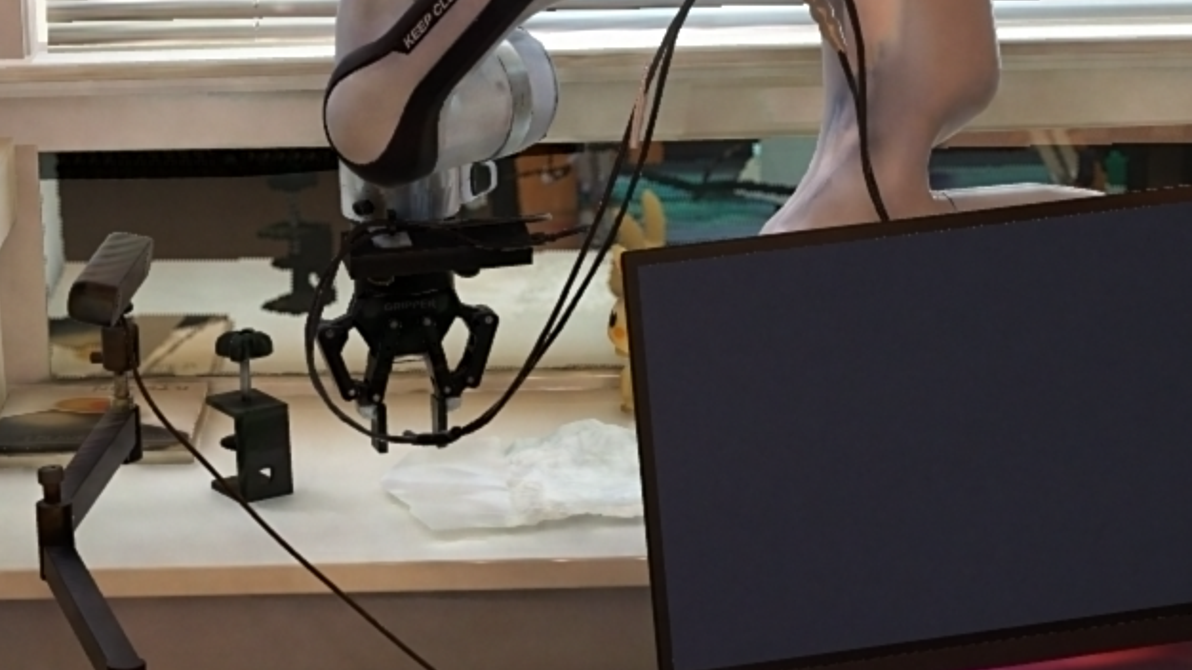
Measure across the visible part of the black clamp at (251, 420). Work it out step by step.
Real span ≈ 13.0 cm
Edges: (229, 331), (270, 498)
Apparent span = √((270 − 229)² + (498 − 331)²) = 172 px
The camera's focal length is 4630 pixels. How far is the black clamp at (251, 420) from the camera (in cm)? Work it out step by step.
Depth = focal length × real span / apparent span = 4630 × 13.0 / 172 = 349.9 cm
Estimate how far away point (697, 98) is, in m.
3.691
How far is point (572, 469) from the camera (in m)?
3.525
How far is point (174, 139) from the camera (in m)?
3.711
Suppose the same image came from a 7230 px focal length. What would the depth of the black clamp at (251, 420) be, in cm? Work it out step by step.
Depth = focal length × real span / apparent span = 7230 × 13.0 / 172 = 546.5 cm
